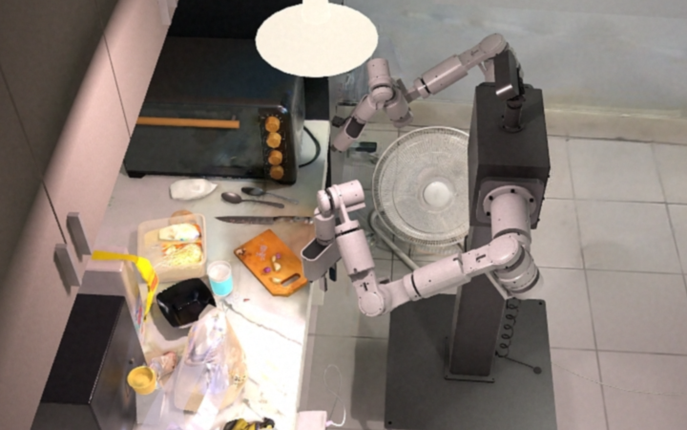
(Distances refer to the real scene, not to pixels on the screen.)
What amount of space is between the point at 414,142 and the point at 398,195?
8.48 inches

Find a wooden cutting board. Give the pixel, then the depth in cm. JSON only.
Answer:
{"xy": [287, 266], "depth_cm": 253.4}

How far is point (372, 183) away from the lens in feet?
11.496

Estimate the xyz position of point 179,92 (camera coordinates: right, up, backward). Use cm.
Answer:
(-48.2, 36.1, -257.0)

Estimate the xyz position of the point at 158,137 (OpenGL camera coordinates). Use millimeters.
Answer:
(-562, 237, -2654)

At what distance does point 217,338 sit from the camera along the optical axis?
7.249 feet

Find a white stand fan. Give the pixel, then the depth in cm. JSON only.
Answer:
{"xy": [418, 182], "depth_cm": 341.5}

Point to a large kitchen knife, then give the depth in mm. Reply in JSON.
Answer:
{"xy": [300, 220], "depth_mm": 2652}

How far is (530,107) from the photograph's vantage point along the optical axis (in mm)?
2300

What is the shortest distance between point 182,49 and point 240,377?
1075mm

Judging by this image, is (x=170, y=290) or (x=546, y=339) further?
(x=546, y=339)

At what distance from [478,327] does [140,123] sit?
4.026 feet

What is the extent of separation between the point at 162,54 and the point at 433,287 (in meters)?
1.195

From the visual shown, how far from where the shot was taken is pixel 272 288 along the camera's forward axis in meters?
2.480

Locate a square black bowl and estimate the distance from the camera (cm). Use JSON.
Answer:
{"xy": [183, 298], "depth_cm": 244.7}

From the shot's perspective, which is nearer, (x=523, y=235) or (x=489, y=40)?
(x=523, y=235)

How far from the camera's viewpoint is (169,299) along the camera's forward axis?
242.5 centimetres

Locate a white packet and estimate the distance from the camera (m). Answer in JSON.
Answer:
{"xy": [179, 192], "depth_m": 2.713}

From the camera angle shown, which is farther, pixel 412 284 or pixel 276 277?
pixel 276 277

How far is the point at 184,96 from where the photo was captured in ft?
8.391

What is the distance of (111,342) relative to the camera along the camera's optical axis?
1985 mm

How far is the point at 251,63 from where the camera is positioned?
2.658 meters
